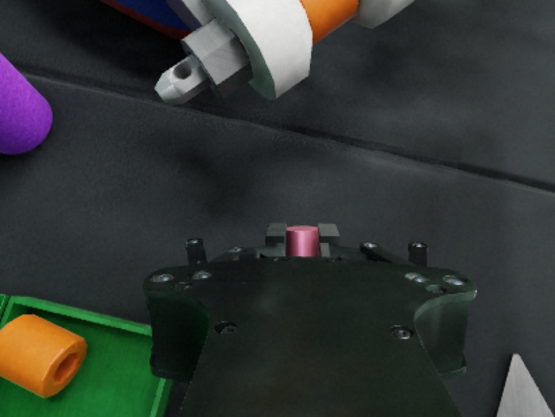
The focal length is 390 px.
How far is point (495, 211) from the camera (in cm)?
23.0
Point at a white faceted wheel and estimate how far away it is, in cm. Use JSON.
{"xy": [266, 31], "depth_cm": 12.9}
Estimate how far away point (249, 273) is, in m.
0.110
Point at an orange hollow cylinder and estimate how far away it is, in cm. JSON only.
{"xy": [51, 355], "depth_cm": 18.8}
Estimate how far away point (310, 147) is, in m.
0.244
